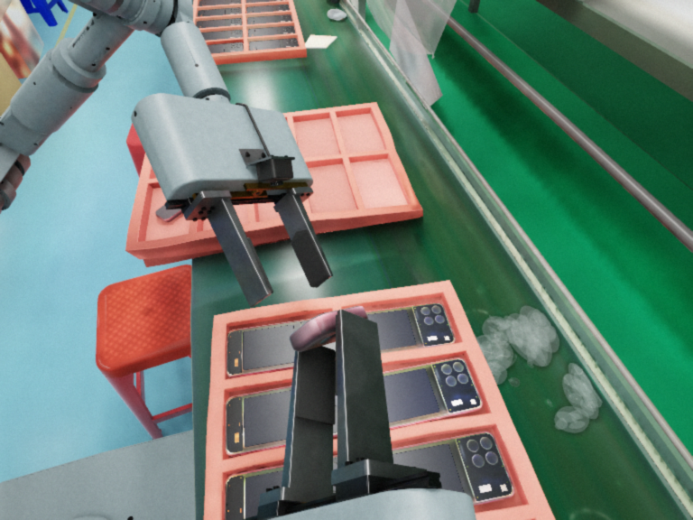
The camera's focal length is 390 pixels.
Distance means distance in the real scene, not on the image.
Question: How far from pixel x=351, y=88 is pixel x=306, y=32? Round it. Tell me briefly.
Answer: ~17 inches

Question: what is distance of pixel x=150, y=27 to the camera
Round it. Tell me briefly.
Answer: Estimated at 15 inches.

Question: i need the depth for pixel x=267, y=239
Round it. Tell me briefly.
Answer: About 30 inches.

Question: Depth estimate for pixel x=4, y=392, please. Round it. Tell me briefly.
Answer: Looks like 54 inches.

